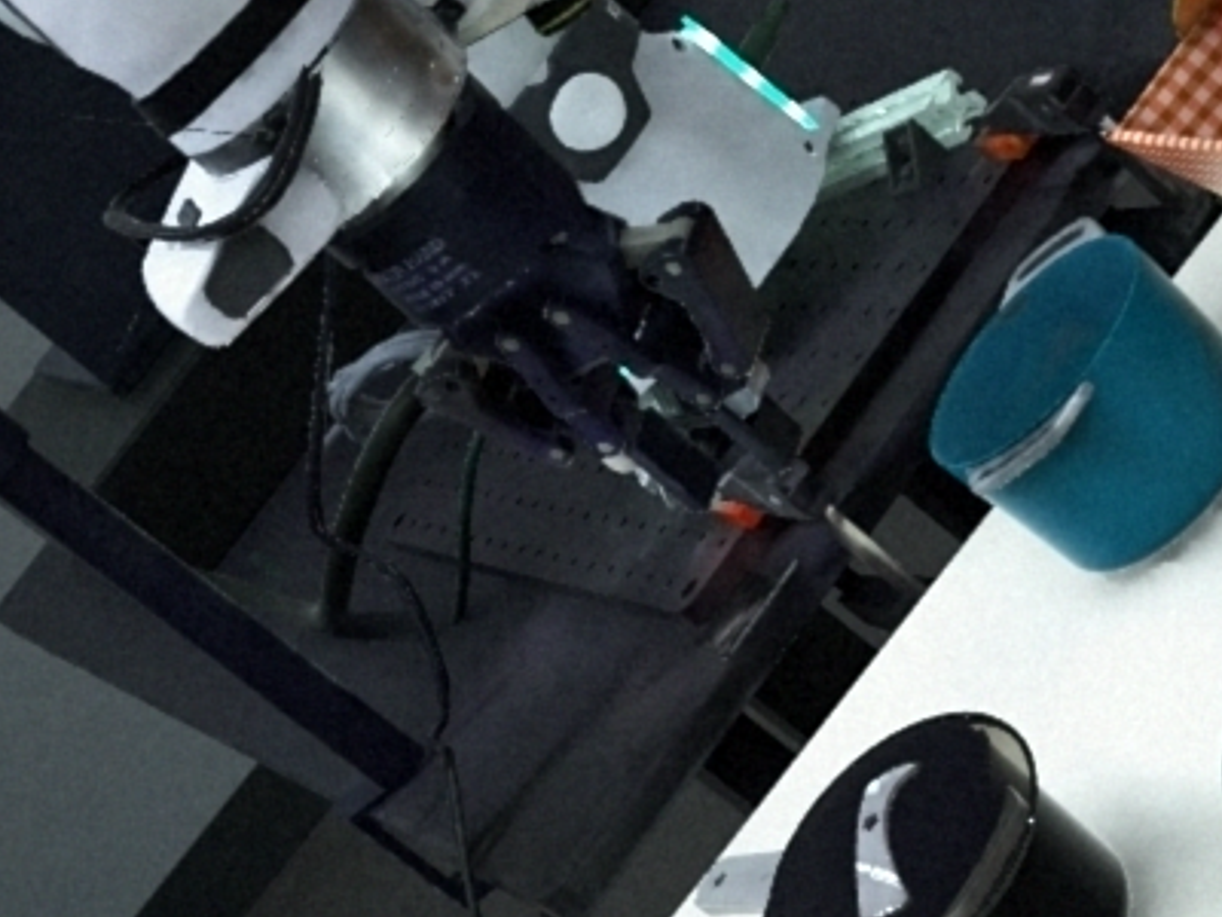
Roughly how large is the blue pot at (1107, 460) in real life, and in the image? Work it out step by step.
Physical size ≈ 10.9 cm
Edges: (1014, 521), (1185, 293)
Size in the image = √((1185 − 1014)² + (521 − 293)²) = 285 px
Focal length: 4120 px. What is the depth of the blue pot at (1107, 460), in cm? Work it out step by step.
Distance = focal length × physical size ÷ size in the image = 4120 × 10.9 ÷ 285 = 157.6 cm
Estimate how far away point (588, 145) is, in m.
1.847
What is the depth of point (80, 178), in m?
2.437
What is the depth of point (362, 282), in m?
2.471
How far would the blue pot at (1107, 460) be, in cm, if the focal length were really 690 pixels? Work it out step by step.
Distance = focal length × physical size ÷ size in the image = 690 × 10.9 ÷ 285 = 26.4 cm
